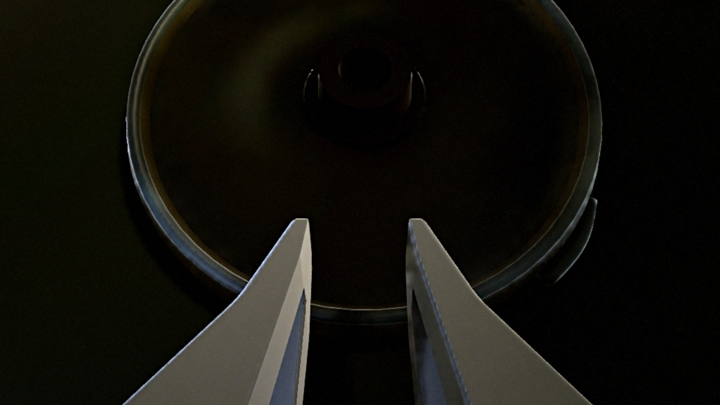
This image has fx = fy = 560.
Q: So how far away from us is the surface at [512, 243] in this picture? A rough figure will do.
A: 16 cm
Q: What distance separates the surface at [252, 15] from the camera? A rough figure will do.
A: 19 cm
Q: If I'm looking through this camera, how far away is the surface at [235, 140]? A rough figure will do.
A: 17 cm
